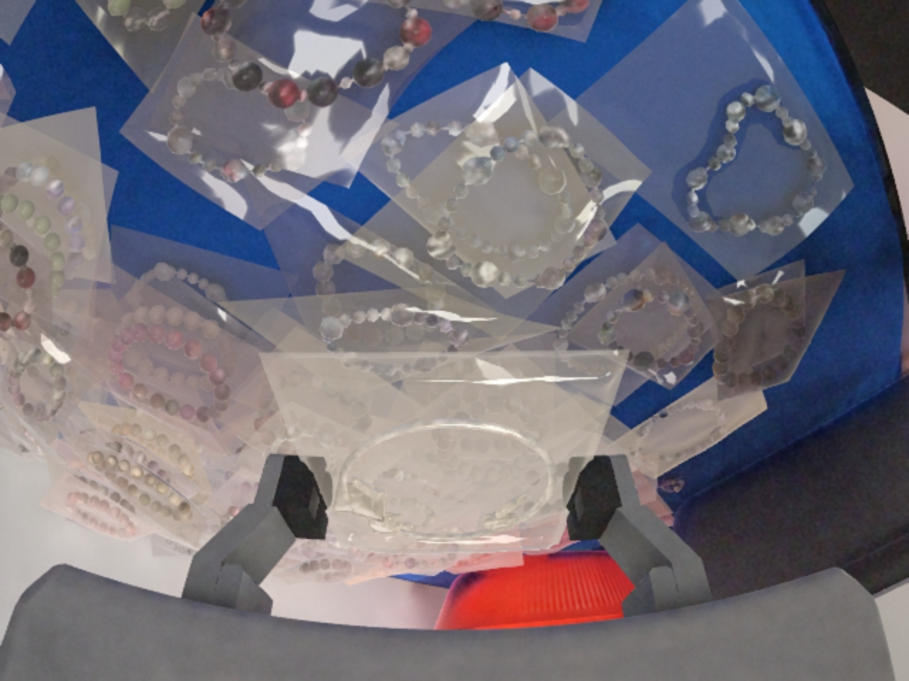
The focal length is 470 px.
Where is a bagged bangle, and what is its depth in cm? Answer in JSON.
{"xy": [509, 420], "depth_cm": 9.5}
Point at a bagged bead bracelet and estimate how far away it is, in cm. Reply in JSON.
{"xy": [523, 175], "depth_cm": 12.8}
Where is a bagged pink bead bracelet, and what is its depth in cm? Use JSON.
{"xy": [175, 379], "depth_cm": 18.0}
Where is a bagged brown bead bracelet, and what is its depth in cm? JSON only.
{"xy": [770, 312], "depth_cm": 16.7}
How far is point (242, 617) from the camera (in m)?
0.07
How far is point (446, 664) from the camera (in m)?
0.07
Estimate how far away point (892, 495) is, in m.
0.19
